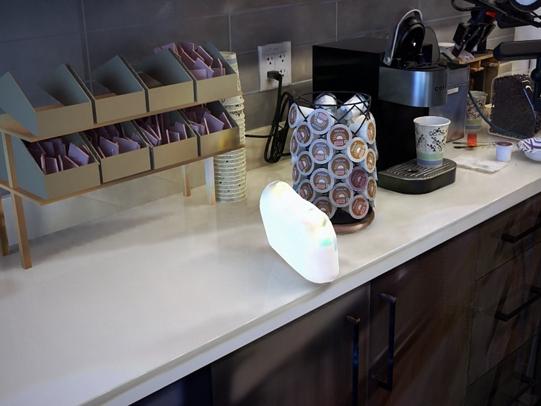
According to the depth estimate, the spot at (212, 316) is 1.24 m from the camera.
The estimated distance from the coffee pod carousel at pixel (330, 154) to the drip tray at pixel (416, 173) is 0.38 m.
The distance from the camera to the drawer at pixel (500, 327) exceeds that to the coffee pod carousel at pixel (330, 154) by 0.45 m.
